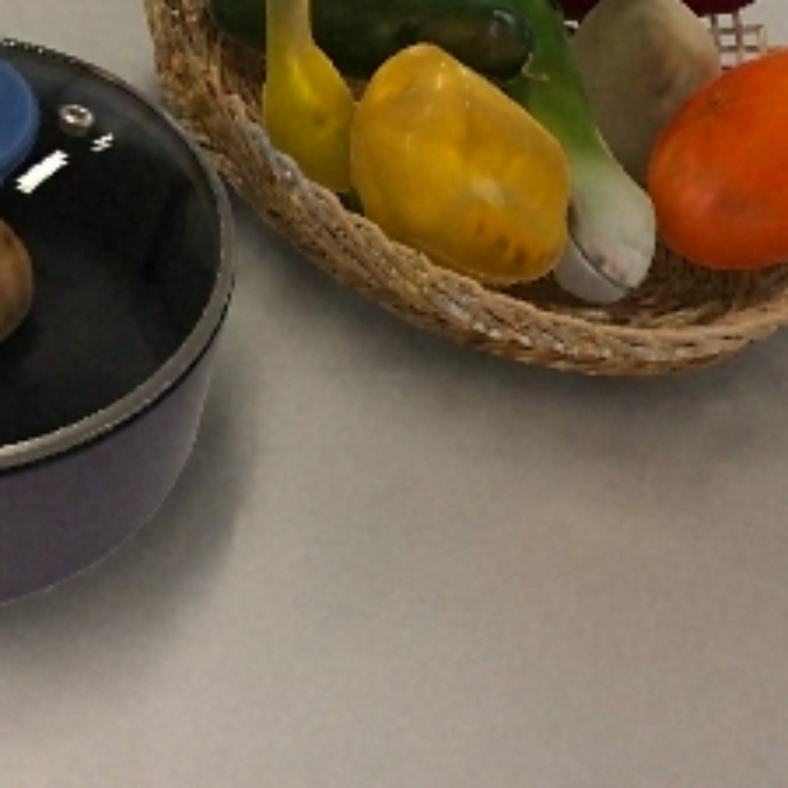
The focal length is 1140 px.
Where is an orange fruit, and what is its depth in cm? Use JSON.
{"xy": [786, 190], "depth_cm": 40.0}
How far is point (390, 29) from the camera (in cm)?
42.5
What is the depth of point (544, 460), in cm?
40.8
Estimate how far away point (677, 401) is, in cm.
43.6
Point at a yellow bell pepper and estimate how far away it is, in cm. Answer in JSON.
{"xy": [443, 190], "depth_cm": 37.6}
